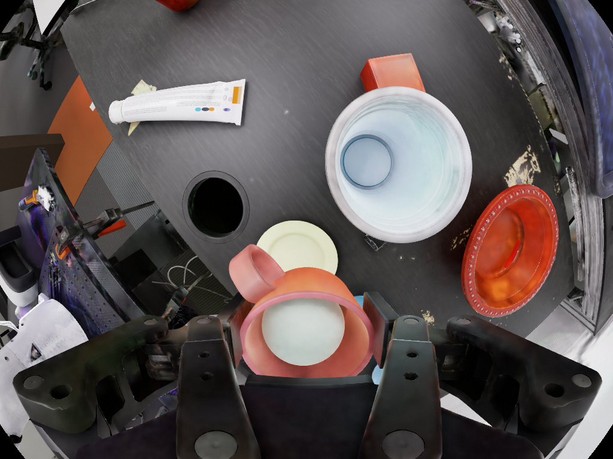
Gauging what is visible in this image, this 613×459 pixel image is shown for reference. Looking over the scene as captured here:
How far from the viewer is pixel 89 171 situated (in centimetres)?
101.8

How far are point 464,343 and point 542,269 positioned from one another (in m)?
0.33

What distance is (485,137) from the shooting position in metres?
0.24

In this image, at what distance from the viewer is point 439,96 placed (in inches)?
9.15

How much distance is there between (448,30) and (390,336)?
344 millimetres

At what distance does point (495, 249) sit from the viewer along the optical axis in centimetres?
27.6

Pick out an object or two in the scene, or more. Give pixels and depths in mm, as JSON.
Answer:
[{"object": "white tube", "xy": [200, 100], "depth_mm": 228}, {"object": "red bowl", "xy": [516, 259], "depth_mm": 276}, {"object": "bar clamp", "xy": [102, 226], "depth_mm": 328}]

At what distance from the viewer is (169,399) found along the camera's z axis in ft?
1.27

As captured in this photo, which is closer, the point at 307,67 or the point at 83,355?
the point at 83,355

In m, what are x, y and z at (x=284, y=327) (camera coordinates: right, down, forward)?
(-0.009, 0.041, 0.097)

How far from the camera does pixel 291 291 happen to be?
90 millimetres

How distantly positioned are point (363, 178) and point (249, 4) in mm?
257

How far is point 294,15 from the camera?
0.700ft

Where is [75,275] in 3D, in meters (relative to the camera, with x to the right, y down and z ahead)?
(-0.399, 0.079, 0.296)

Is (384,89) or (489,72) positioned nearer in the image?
(384,89)

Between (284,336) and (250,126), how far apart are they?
228mm

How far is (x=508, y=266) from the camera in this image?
0.28 meters

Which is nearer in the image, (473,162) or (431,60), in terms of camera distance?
(431,60)
